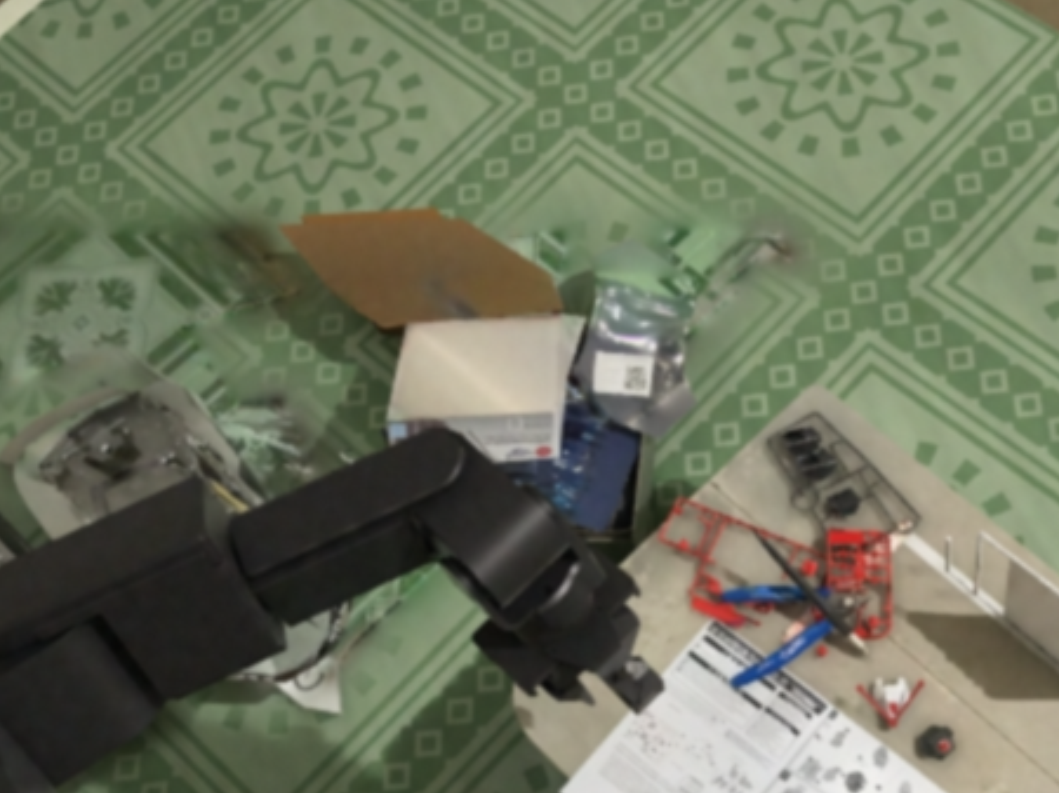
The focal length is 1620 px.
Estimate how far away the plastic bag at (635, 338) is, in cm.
158.7
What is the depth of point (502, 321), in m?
1.573
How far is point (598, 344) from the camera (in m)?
1.574
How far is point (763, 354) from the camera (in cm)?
164.0
